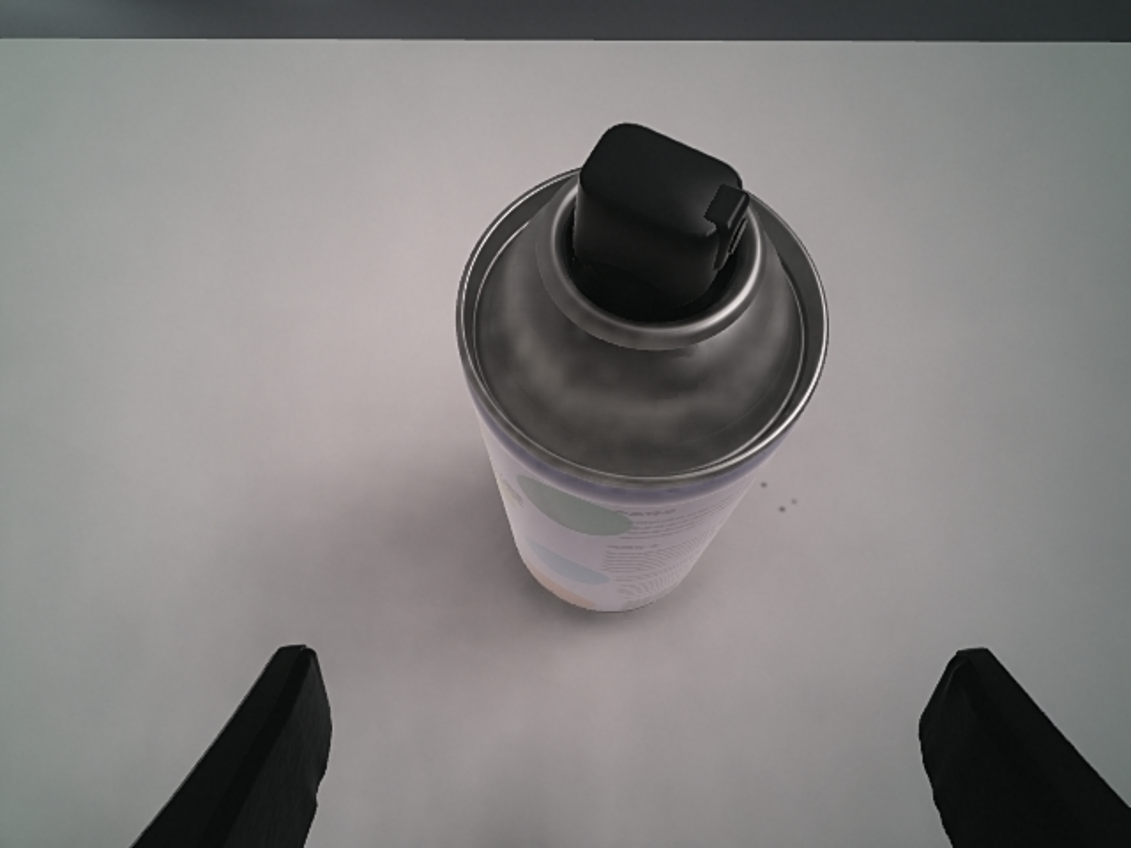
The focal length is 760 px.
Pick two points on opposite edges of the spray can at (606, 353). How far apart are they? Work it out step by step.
True span ≈ 5.9 cm
Edge pixels: (470, 254), (763, 468)
Apparent span = √((763 - 470)² + (468 - 254)²) = 363 px
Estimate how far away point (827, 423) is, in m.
0.255
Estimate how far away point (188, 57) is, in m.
0.320
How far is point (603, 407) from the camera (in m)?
0.107
